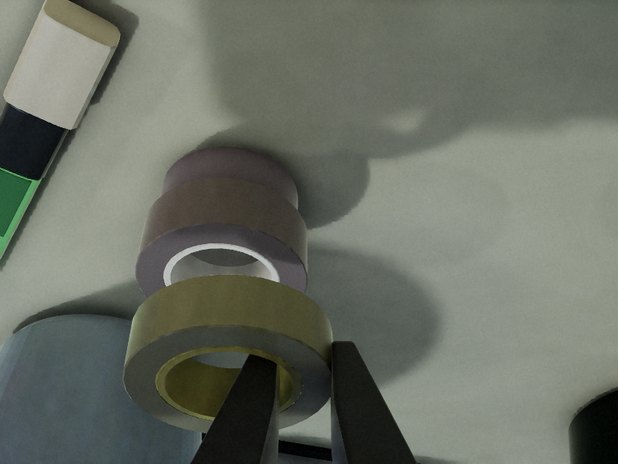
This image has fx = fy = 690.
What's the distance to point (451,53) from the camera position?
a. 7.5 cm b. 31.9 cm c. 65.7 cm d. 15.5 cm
d.
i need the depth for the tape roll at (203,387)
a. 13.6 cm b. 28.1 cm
a.
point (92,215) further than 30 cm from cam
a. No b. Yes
a.
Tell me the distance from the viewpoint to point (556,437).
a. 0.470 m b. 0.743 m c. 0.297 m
c.
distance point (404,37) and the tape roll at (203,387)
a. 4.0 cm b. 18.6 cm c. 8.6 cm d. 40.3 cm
c.
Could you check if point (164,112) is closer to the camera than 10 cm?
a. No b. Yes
a.
